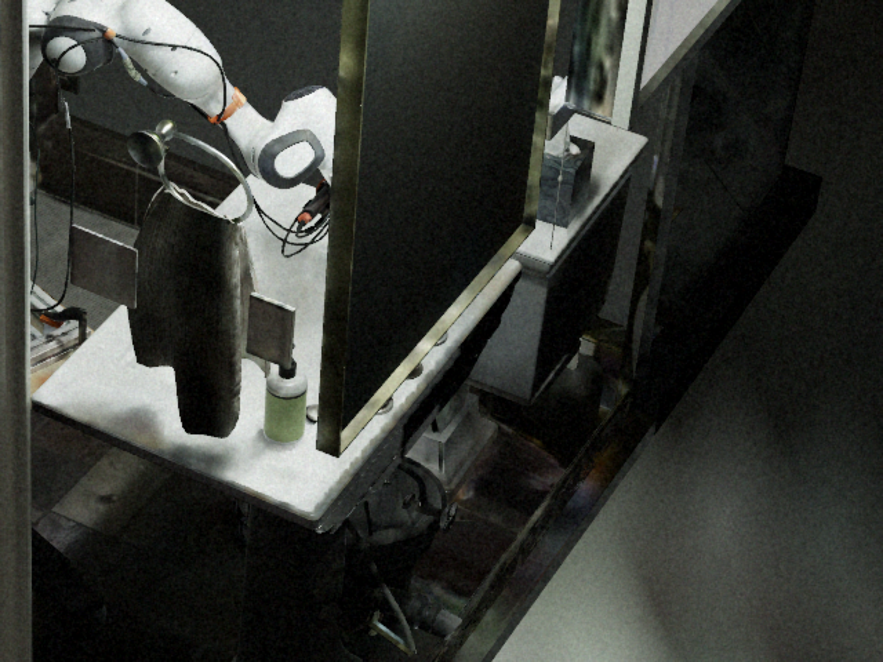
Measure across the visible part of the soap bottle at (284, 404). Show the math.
Real size ≈ 6.6 cm
Endpoints: (265, 404), (306, 406)
Size in pixels = √((306 - 265)² + (406 - 404)²) = 41 px
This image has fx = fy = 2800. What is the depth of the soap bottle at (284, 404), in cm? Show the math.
Distance = focal length × real size / size in pixels = 2800 × 6.6 / 41 = 450.7 cm
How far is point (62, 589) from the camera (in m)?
5.288
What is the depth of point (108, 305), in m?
6.180
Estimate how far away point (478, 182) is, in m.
4.579
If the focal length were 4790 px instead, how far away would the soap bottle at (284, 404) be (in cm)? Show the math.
Distance = focal length × real size / size in pixels = 4790 × 6.6 / 41 = 771.1 cm
